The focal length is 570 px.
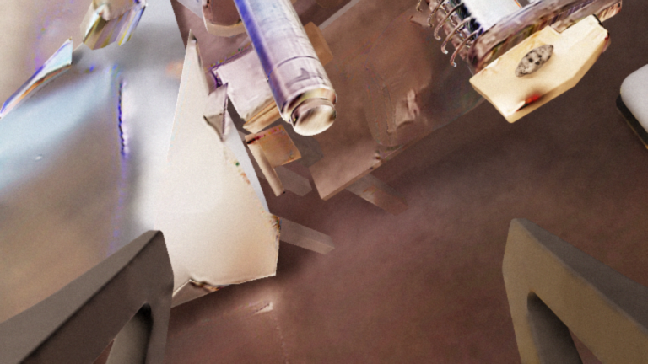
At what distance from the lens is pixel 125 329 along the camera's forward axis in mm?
104

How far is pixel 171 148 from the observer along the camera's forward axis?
881mm

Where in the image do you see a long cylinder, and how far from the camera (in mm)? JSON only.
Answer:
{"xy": [292, 59], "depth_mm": 386}

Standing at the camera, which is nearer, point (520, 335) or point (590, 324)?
point (590, 324)

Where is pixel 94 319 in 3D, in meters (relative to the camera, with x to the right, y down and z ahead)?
(-0.033, 0.020, 0.082)

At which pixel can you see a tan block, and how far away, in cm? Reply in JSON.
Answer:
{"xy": [497, 87], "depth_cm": 37.1}

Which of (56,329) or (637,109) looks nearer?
(56,329)

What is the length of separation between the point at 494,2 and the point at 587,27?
67 millimetres

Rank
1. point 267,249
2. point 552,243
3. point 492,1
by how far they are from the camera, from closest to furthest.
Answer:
point 552,243 < point 492,1 < point 267,249

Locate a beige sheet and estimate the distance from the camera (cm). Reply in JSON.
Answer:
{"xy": [249, 229], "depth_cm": 117.0}

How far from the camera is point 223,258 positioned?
1.243 meters

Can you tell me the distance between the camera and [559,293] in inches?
3.50

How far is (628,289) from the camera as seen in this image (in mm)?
77

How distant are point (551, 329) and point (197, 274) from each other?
1232 mm

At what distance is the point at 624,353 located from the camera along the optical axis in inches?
2.80

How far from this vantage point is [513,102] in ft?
1.190

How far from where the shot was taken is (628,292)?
0.076m

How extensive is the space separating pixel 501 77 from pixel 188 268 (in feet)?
3.247

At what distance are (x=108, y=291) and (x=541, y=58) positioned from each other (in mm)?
326

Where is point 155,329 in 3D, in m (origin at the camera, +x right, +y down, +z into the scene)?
(-0.032, 0.028, 0.107)
